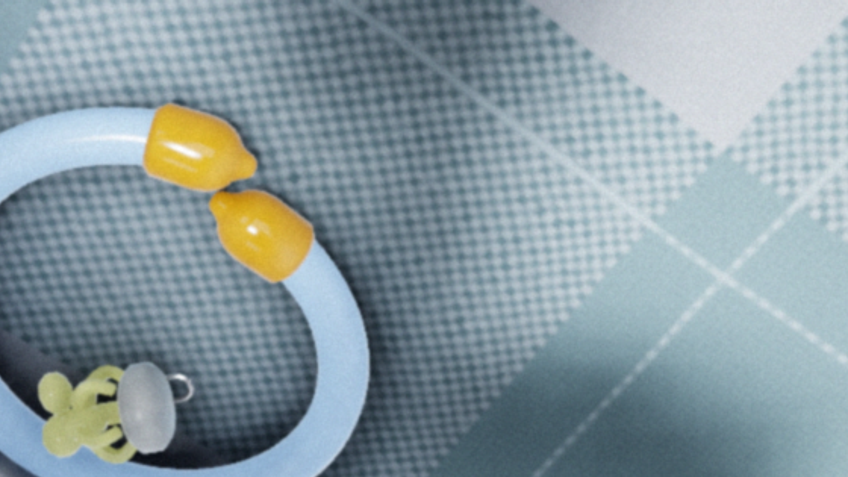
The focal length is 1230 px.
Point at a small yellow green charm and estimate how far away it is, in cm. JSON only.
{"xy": [146, 388], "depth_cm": 15.7}
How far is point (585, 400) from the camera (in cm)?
17.0
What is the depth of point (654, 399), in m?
0.171
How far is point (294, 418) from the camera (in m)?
0.170
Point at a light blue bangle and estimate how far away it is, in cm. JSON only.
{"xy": [58, 143], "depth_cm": 14.2}
